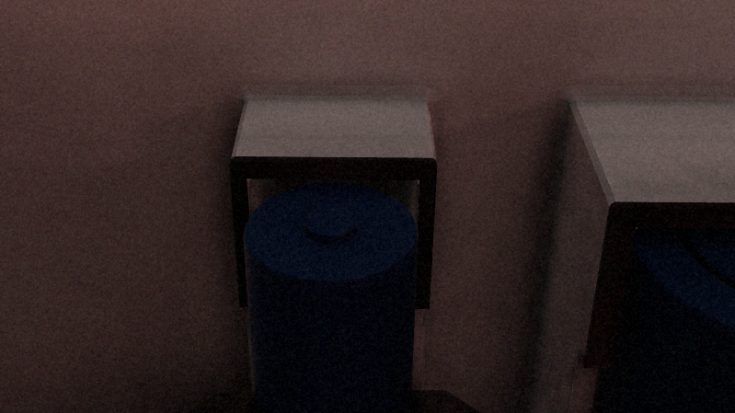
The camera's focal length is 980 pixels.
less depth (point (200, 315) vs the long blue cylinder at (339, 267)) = long blue cylinder at (339, 267)
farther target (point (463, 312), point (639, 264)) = point (463, 312)
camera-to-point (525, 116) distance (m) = 0.10
